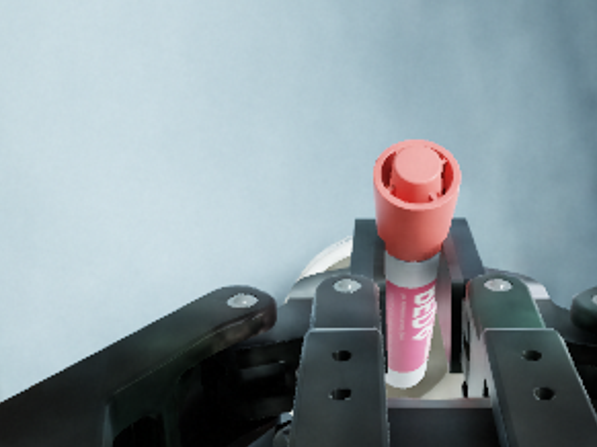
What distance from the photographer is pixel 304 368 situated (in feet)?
0.302

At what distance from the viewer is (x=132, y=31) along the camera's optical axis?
360mm

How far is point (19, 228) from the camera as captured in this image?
0.373 meters

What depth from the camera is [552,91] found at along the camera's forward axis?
0.345 meters

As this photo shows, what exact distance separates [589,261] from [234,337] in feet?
0.943

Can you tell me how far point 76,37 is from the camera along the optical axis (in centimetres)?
36.3

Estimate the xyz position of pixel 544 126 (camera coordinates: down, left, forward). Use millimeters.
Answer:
(-53, -134, 346)

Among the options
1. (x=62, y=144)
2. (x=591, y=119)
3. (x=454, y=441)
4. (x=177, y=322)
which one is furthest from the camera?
(x=62, y=144)

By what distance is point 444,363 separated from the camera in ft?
1.144

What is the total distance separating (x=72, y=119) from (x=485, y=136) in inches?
8.71

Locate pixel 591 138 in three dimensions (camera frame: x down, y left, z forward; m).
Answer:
(-0.047, -0.160, 0.345)

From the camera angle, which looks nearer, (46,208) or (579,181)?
(579,181)

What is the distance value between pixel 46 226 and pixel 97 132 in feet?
0.187

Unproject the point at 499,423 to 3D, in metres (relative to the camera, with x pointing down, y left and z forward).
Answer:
(0.025, -0.025, 0.082)

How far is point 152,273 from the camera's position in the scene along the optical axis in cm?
36.5

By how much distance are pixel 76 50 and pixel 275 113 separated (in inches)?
4.32

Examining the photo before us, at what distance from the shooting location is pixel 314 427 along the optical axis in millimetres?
80

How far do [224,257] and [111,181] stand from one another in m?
0.072

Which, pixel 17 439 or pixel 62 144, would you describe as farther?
pixel 62 144

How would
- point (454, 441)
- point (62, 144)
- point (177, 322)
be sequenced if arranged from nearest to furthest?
point (454, 441) → point (177, 322) → point (62, 144)

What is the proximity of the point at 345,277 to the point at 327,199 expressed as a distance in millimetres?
234

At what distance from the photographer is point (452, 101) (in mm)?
350

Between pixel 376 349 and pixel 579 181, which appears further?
pixel 579 181
